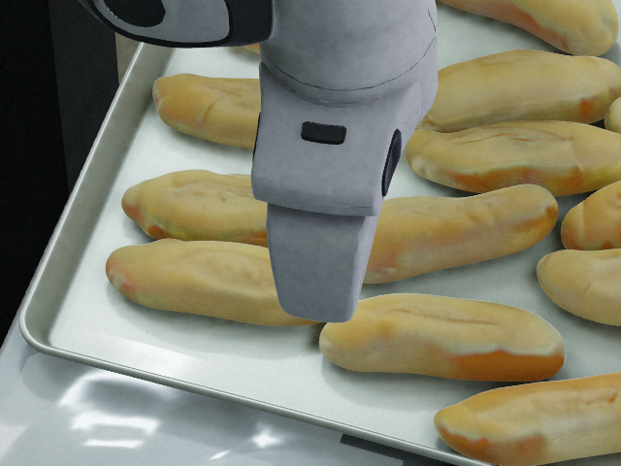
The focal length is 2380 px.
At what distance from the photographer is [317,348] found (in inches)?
60.33

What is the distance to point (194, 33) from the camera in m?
1.115

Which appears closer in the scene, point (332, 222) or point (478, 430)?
point (332, 222)

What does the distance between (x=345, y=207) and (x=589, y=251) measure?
0.445 meters

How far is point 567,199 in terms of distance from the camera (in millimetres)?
1606

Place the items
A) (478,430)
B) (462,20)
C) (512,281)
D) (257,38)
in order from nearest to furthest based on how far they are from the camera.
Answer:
1. (257,38)
2. (478,430)
3. (512,281)
4. (462,20)

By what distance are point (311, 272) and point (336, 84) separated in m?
0.097

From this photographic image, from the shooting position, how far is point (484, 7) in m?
1.682

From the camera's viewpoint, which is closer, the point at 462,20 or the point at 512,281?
the point at 512,281

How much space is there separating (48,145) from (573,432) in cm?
89.2

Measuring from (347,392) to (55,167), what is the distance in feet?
2.644

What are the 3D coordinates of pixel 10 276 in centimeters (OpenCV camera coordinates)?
(-30.7, 4.4, 243.4)

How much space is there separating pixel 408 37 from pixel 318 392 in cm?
42.8

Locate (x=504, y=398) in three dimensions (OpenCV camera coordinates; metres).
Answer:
(0.120, 0.103, 1.481)

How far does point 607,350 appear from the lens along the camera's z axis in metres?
1.535

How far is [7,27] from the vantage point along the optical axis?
210.9 cm

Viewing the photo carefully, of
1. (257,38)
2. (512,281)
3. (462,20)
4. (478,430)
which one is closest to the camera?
(257,38)

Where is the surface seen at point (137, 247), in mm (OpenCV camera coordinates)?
(-113, 9, 1556)

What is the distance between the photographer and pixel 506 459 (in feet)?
4.801

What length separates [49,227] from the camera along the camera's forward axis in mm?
2340

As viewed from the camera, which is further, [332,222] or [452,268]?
[452,268]

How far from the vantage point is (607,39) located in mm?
1663

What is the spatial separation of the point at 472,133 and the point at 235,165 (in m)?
0.162
